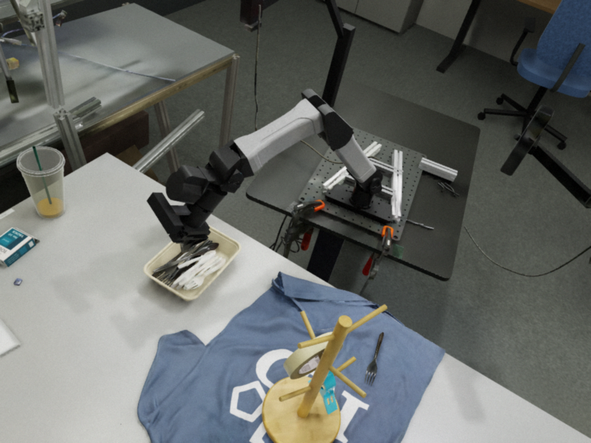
<question>Taking depth into account, what's the distance between the wooden mug tree at pixel column 299, row 398 and the small teal box at pixel column 22, row 244?</question>
<answer>around 0.732 m</answer>
<question>If you measured from the camera, how much farther would the plastic cup at pixel column 45, row 199 be than the light blue clamp at pixel column 329, row 384?</question>
<answer>around 0.271 m</answer>
<question>Which is more close to camera, the wooden mug tree at pixel column 299, row 398 or the black plastic utensil at pixel column 201, row 251?</question>
<answer>the wooden mug tree</answer>
<question>Would you say the point at column 225, row 432 sits under 2 m away from the camera? Answer yes or no.</question>
<answer>yes</answer>
<question>What's the camera's distance to the small teal box at pixel column 22, row 244?</question>
<answer>around 1.164 m</answer>
<question>For this photo, is the point at column 228, row 436 or the point at column 300, row 337 closer to the camera?</question>
<answer>the point at column 228, row 436</answer>
<question>Figure out whether the point at column 210, row 58 or the point at column 254, row 376 is nearer the camera.</question>
<answer>the point at column 254, row 376</answer>
